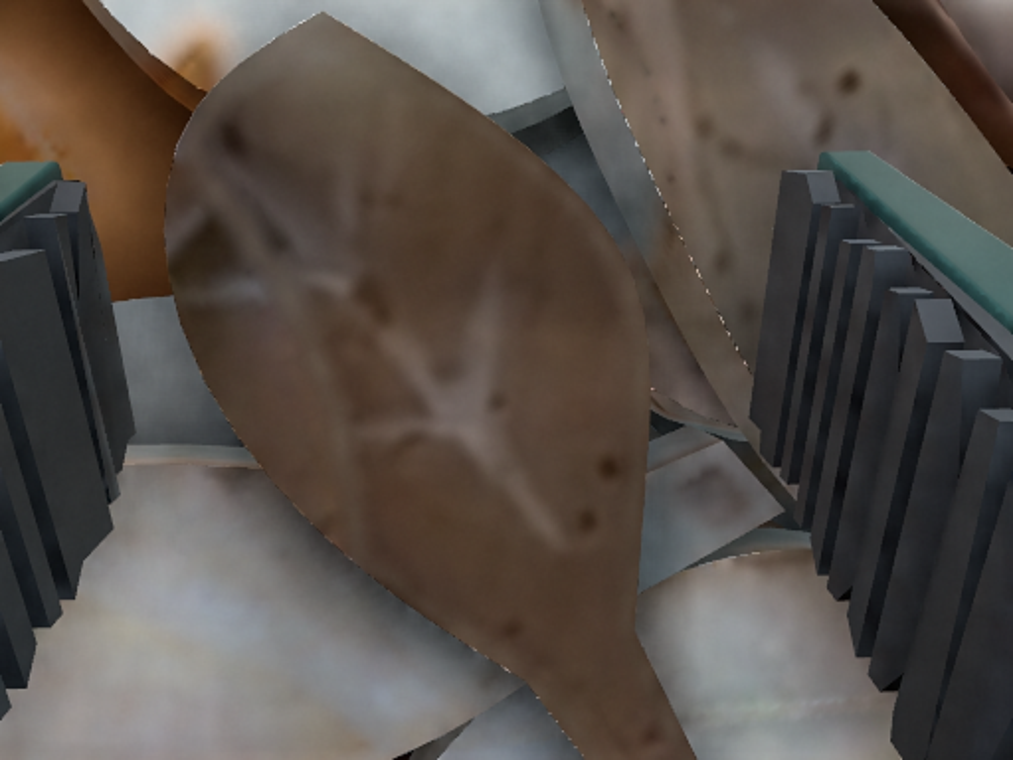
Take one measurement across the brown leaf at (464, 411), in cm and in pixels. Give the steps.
True size: about 3.8 cm
Endpoints: (340, 551), (615, 242)
Apparent size = sqrt((615 - 340)^2 + (551 - 242)^2) = 414 px
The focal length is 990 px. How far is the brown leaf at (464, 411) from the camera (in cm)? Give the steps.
Depth = focal length * true size / apparent size = 990 * 3.8 / 414 = 9.1 cm
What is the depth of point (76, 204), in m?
0.070
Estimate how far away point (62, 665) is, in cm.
9.7
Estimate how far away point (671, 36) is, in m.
0.092
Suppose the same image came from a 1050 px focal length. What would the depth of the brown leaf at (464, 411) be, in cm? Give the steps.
Depth = focal length * true size / apparent size = 1050 * 3.8 / 414 = 9.6 cm
